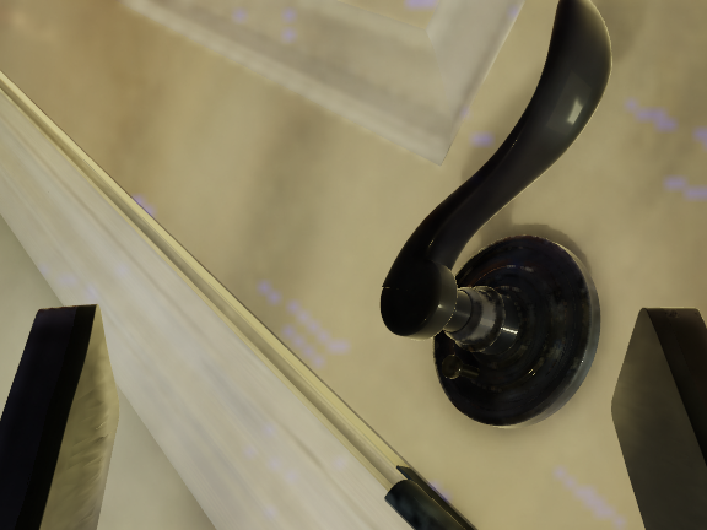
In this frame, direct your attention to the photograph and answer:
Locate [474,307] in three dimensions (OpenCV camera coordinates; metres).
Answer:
(0.038, 0.013, 0.293)

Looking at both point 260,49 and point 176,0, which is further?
point 176,0

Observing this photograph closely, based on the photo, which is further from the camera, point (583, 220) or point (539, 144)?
point (583, 220)

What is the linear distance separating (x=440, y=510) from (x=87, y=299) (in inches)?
11.31

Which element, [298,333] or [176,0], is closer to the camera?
[298,333]

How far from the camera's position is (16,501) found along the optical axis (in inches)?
3.70

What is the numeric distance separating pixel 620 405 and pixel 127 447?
1.281 feet

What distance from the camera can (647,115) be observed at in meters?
0.302

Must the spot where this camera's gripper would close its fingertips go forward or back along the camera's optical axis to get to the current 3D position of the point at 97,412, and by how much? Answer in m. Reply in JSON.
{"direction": "back", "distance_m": 0.019}

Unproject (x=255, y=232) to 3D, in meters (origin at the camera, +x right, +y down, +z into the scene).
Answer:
(-0.047, -0.016, 0.449)

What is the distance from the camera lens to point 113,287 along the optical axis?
52.1cm

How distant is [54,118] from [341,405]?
410 mm

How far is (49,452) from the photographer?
99mm

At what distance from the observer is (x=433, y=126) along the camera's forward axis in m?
0.389

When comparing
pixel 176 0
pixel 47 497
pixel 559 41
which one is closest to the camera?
pixel 47 497

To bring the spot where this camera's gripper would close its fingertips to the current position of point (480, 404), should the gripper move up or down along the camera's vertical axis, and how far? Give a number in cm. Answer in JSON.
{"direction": "down", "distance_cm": 3.8}

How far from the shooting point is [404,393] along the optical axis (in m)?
0.348

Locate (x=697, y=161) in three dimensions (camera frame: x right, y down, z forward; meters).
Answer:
(0.104, -0.031, 0.284)

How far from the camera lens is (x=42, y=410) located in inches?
4.07

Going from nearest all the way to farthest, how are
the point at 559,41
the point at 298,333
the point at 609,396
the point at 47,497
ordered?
1. the point at 47,497
2. the point at 559,41
3. the point at 609,396
4. the point at 298,333

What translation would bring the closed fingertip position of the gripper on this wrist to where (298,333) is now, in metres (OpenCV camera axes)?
(-0.026, 0.021, 0.272)

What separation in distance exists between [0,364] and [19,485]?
57.4 centimetres

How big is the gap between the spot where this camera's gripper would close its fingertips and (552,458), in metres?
0.180

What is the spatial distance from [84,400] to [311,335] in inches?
11.39

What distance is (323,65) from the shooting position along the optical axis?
1.516 ft

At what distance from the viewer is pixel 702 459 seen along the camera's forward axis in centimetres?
10.1

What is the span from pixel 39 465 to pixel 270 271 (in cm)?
33.4
